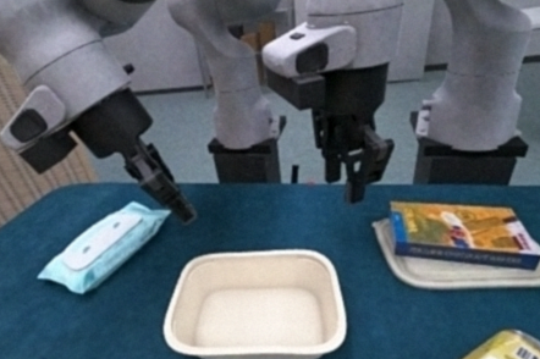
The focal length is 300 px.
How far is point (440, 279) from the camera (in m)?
0.368
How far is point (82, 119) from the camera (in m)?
0.288
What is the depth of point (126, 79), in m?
0.305
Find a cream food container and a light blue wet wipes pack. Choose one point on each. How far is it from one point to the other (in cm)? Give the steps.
Cream food container: at (307, 309), depth ≈ 35.9 cm
Light blue wet wipes pack: at (137, 224), depth ≈ 50.3 cm
Gap across the image ≈ 26.8 cm
Depth gap = 50.3 - 35.9 = 14.4 cm
Straight-line distance = √(gap across the image² + depth gap²) = √(26.8² + 14.4²) = 30.4 cm
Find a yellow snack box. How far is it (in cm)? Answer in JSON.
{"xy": [500, 237], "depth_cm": 37.0}
